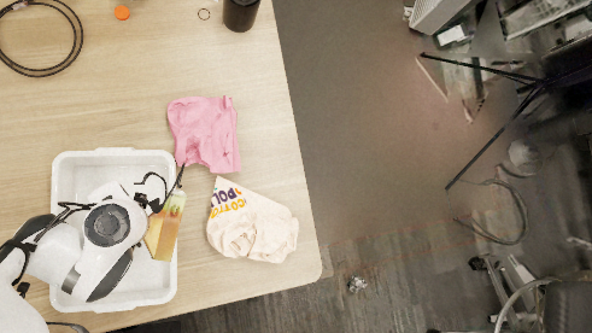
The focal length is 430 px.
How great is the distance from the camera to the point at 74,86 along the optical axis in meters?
1.092

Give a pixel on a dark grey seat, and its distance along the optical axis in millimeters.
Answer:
(568, 313), 1491 millimeters

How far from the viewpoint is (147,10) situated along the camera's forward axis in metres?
1.160

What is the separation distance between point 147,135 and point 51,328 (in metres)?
0.510

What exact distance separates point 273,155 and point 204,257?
327 millimetres

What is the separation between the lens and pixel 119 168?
3.564 feet

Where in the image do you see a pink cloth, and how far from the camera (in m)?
(211, 132), 1.105 m

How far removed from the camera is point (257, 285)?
3.687ft

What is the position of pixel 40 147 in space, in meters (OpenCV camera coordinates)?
(-0.630, -0.046, 1.055)

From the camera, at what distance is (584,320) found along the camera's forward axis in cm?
149.7

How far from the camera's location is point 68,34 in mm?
1106

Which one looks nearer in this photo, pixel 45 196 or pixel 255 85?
pixel 45 196

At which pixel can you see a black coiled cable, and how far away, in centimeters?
(5, 10), 107.1 centimeters

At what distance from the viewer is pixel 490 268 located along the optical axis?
1.961m

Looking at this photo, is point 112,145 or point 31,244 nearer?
point 31,244

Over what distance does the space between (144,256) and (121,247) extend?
0.400 metres

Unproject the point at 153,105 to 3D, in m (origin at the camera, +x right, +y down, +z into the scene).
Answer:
(-0.375, -0.161, 1.129)

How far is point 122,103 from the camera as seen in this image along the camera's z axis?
1.112 meters

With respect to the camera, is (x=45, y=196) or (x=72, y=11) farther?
(x=72, y=11)

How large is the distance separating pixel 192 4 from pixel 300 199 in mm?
621
